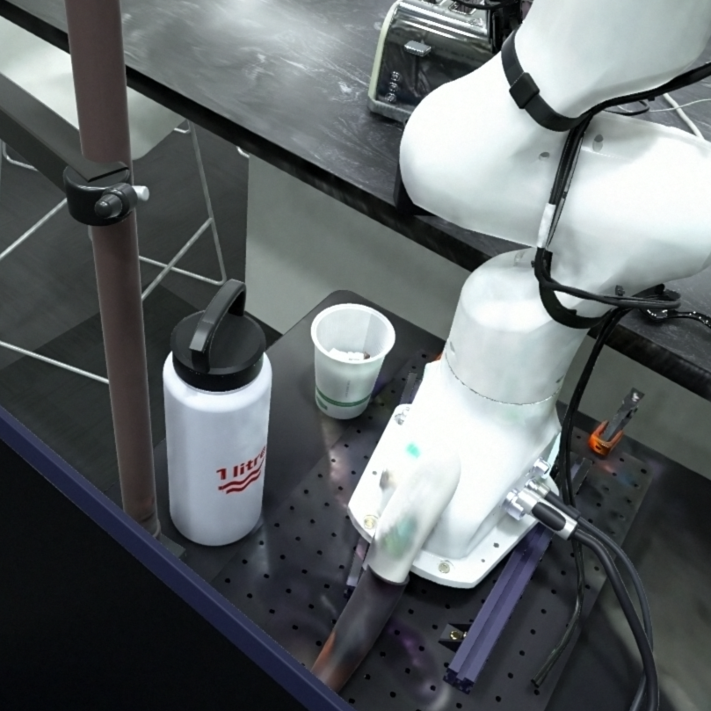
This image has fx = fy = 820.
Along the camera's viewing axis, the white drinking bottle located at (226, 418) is 26 in out.
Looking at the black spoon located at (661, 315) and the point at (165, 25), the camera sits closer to the black spoon located at (661, 315).
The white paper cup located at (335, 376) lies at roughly 35 in from the camera.
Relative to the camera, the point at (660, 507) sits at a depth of 36 in.
